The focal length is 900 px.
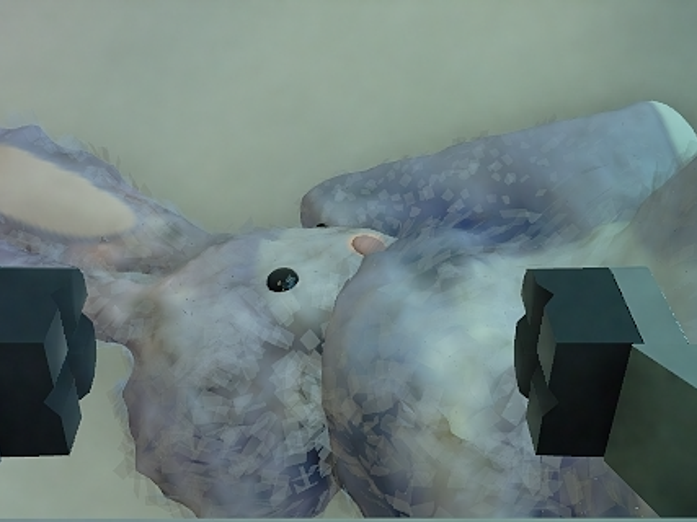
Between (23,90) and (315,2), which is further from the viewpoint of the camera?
(23,90)

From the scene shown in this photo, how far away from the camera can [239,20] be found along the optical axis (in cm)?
36.4

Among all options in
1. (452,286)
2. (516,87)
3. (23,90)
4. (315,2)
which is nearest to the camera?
(452,286)

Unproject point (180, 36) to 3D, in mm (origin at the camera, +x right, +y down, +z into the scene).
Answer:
(-70, -93, 372)

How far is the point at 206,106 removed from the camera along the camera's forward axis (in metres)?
0.366

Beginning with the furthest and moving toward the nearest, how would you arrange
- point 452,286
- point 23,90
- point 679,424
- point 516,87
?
point 23,90 > point 516,87 > point 452,286 > point 679,424

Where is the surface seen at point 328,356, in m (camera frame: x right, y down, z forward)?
(-0.005, 0.025, 0.234)

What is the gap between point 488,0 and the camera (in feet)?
1.089

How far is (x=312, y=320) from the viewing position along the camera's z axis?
0.247 m

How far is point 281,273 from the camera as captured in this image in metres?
0.254

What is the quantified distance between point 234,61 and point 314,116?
43mm

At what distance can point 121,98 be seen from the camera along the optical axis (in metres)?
0.379

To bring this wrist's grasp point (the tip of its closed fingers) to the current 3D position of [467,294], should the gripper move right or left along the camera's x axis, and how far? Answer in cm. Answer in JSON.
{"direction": "right", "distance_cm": 3.7}

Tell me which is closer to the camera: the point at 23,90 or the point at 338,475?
the point at 338,475

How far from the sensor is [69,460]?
373 mm

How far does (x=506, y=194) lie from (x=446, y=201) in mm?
19

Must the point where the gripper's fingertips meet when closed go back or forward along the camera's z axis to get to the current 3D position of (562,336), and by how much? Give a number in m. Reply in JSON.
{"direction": "back", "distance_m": 0.019}

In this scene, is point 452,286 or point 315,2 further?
point 315,2

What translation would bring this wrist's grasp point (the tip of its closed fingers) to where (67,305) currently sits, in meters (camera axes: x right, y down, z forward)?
(-0.028, 0.000, -0.011)

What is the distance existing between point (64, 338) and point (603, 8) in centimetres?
26.5

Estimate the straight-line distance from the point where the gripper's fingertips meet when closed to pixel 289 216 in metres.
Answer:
0.234

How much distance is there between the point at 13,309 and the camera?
4.02 inches

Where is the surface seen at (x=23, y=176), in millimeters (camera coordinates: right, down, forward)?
(-113, -29, 312)

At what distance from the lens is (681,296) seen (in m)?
0.218

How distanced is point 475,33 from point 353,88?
0.050m
